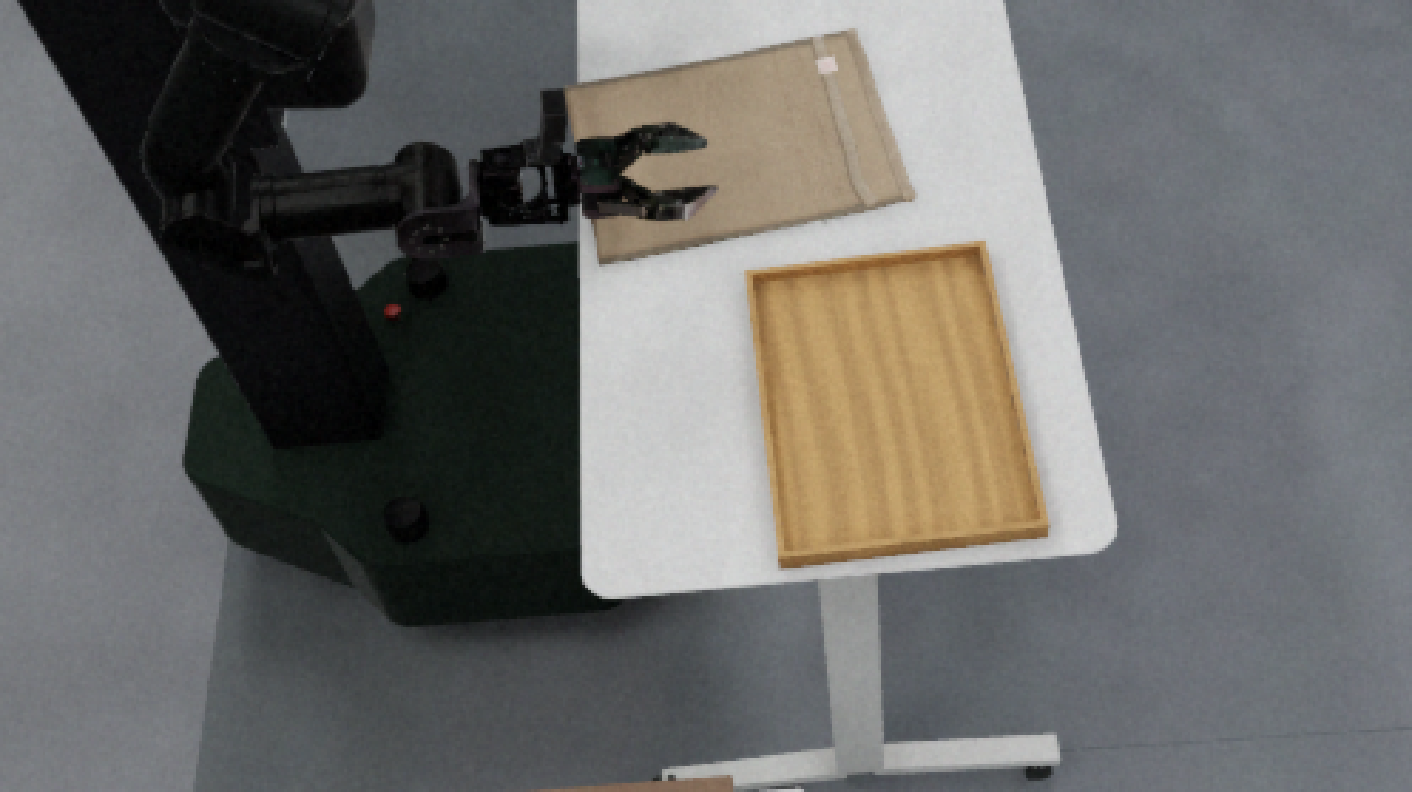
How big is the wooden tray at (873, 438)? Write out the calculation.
Physical size ≈ 28.2 cm
Edges: (770, 417), (1008, 388)
Apparent size = √((1008 − 770)² + (417 − 388)²) = 240 px
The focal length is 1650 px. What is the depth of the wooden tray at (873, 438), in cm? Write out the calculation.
Depth = focal length × physical size ÷ apparent size = 1650 × 28.2 ÷ 240 = 193.9 cm
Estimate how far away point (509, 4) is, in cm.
358.6
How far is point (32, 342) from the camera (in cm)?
315.6
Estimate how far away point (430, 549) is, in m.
2.45
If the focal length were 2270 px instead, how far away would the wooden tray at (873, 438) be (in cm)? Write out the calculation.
Depth = focal length × physical size ÷ apparent size = 2270 × 28.2 ÷ 240 = 266.7 cm
